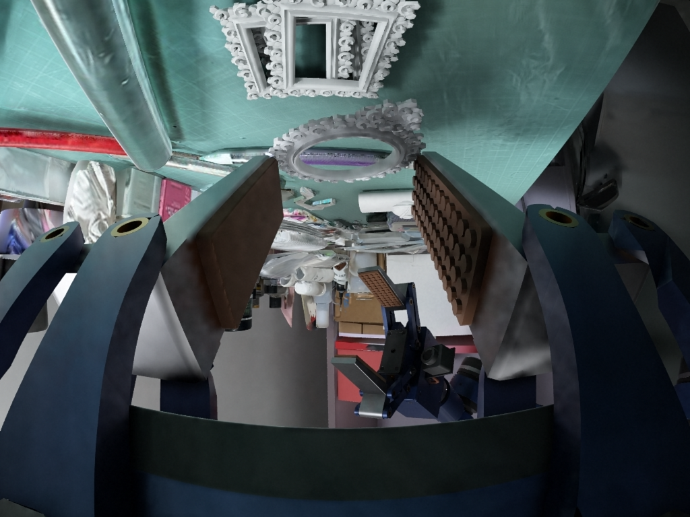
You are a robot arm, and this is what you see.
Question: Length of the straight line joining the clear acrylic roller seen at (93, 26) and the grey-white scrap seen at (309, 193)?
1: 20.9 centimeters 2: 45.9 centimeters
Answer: 1

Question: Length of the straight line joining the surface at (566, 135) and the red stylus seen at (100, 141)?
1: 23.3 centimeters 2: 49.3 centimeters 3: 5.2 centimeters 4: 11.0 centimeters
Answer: 1

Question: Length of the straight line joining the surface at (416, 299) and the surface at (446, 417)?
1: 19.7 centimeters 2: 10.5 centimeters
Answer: 1

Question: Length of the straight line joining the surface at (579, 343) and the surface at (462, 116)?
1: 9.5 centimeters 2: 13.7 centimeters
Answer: 2

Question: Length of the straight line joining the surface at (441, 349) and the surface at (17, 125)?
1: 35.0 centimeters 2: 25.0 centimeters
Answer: 1

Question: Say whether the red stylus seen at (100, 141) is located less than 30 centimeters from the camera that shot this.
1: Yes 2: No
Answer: 1

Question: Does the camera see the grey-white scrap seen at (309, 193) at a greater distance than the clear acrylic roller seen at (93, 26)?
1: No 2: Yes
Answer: 2

